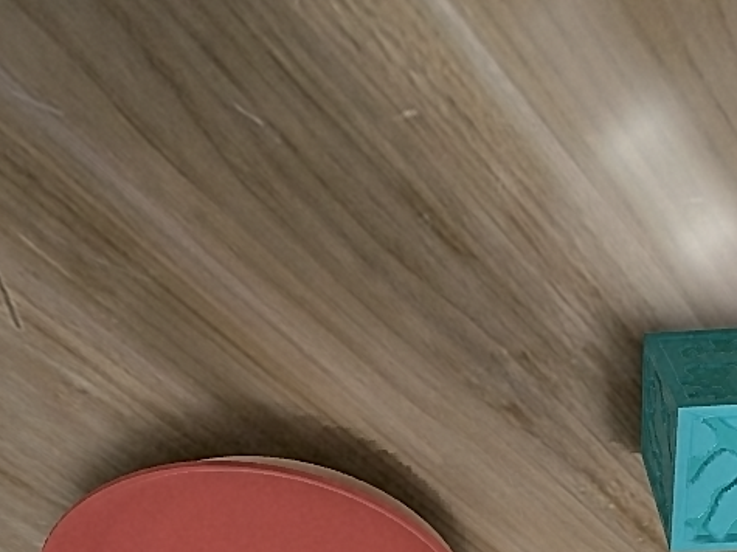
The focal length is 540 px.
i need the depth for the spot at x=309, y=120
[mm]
179 millimeters.

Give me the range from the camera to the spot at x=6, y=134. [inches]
8.2 inches.

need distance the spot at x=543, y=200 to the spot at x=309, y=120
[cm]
7.2 centimeters.

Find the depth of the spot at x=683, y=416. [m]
0.117 meters.

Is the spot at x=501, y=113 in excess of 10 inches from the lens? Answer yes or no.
No.

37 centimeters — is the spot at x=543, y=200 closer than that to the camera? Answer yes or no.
Yes.

